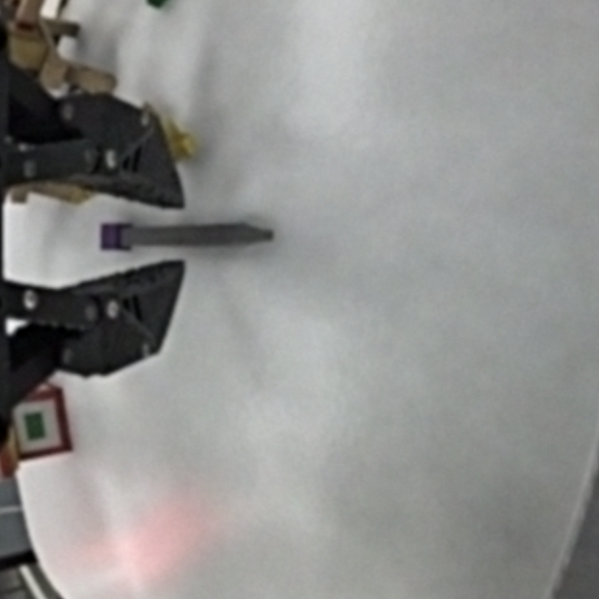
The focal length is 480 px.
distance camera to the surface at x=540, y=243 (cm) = 12
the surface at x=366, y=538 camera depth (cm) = 16
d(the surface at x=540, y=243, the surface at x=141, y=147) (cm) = 13
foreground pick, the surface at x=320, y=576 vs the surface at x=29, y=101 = surface at x=29, y=101
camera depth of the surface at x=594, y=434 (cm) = 11
